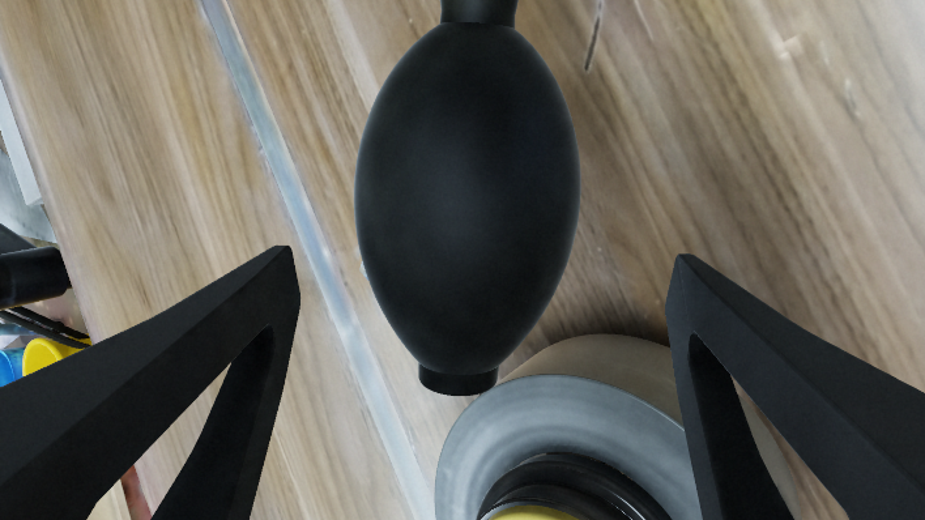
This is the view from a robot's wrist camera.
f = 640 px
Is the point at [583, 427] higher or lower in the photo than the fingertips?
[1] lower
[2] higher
1
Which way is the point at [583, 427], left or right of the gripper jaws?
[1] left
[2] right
2
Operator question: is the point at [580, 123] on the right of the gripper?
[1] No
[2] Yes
2
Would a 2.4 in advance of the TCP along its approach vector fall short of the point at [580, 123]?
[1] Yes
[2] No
1
